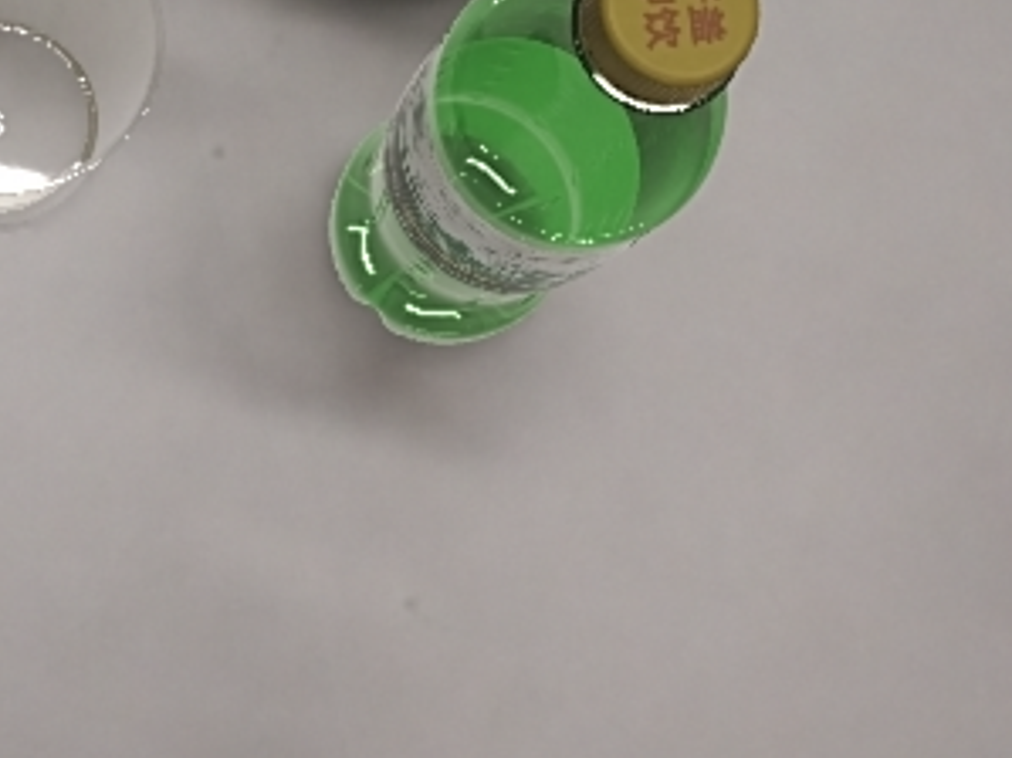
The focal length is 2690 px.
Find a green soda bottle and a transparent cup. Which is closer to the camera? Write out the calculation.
Green soda bottle: pixel (536, 109), depth ≈ 52.4 cm
Transparent cup: pixel (55, 8), depth ≈ 68.8 cm
Compare the depths: 52.4 < 68.8
Closer: green soda bottle
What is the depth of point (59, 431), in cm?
69.8
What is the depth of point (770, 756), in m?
0.715
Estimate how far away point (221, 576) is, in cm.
69.9
